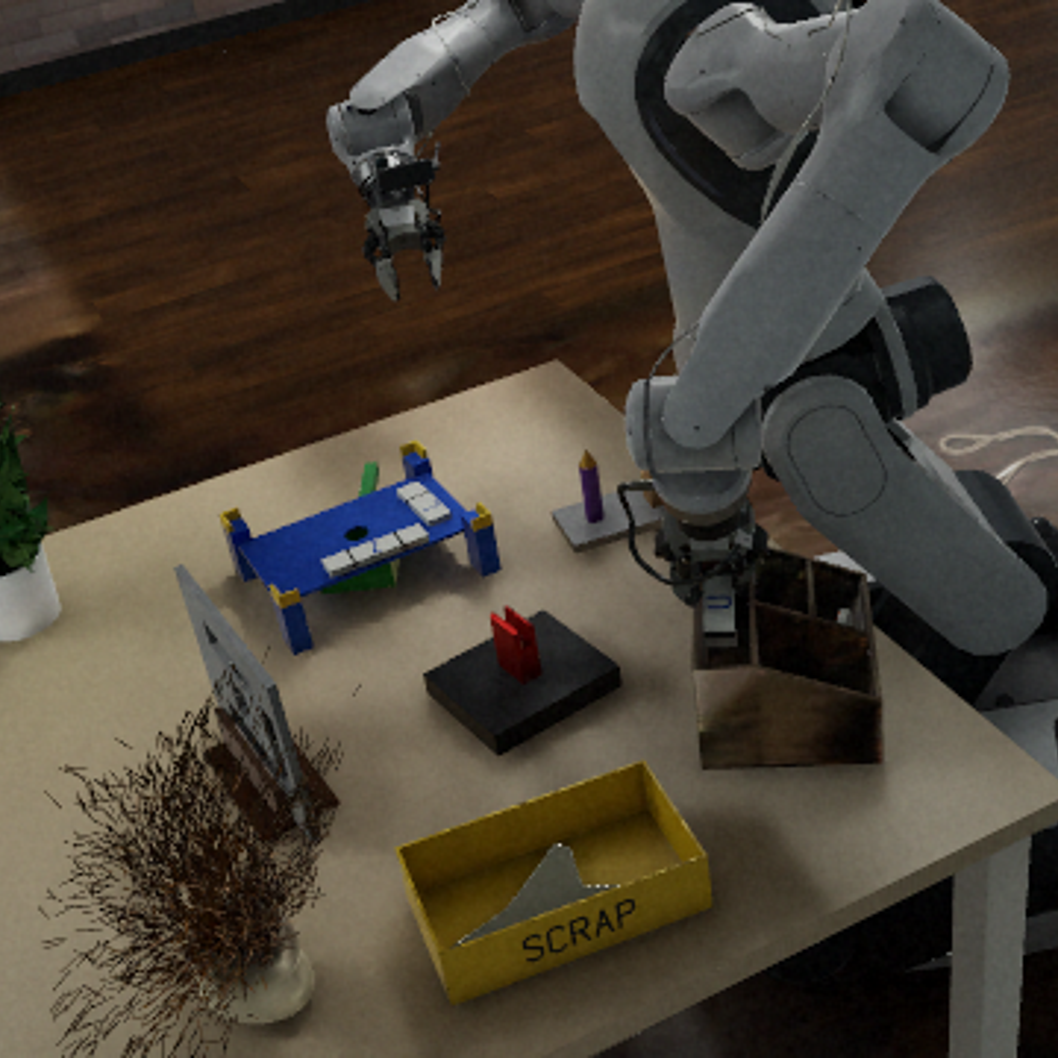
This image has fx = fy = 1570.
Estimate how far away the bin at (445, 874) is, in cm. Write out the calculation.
Physical span ≈ 23.9 cm
Opposite edges: (420, 927), (687, 827)
Span in pixels = sqrt((687 - 420)^2 + (927 - 827)^2) = 285 px
Depth = focal length * physical span / span in pixels = 1570 * 23.9 / 285 = 131.7 cm
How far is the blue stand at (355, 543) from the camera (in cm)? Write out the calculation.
Physical span ≈ 23.8 cm
Opposite edges: (264, 581), (458, 501)
Span in pixels = sqrt((458 - 264)^2 + (581 - 501)^2) = 210 px
Depth = focal length * physical span / span in pixels = 1570 * 23.8 / 210 = 177.9 cm
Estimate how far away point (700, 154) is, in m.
1.607
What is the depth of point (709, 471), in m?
1.281
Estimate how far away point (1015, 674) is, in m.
2.283
